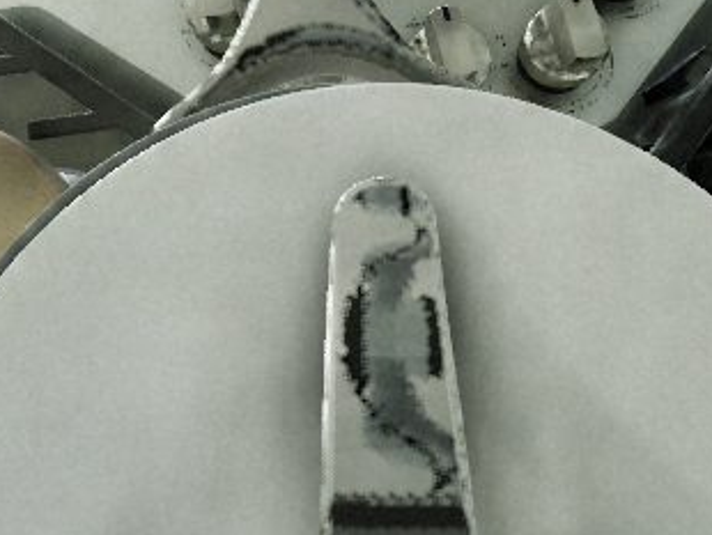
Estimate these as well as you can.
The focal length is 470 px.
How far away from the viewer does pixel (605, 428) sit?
96 millimeters
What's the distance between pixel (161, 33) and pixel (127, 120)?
71 millimeters
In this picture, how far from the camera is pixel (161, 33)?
248 millimeters
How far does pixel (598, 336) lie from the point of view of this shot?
96 millimeters
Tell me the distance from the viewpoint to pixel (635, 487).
96 millimeters
